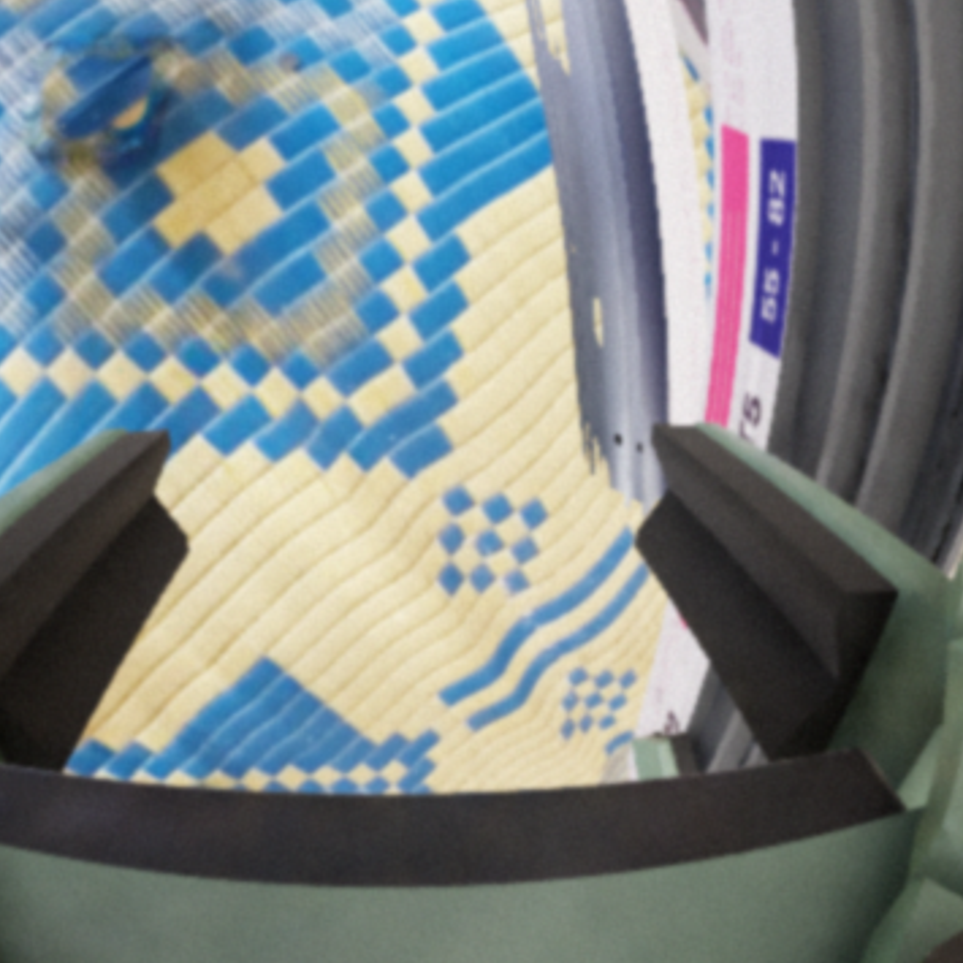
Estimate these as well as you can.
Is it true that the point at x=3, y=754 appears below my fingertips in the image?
Yes.
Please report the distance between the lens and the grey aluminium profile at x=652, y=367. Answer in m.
Approx. 0.304m.
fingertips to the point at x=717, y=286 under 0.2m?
Yes.
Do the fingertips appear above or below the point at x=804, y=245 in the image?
Below.
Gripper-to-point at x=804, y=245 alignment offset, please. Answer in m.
Right 0.079m and up 0.045m.
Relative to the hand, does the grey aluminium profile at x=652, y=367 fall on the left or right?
Right.
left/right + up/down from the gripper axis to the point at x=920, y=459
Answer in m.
Right 0.131m and up 0.002m.
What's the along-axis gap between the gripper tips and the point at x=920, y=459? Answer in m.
Approx. 0.014m.
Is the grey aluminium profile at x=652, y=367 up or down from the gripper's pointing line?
Down.
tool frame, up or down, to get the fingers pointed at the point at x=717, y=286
Up.
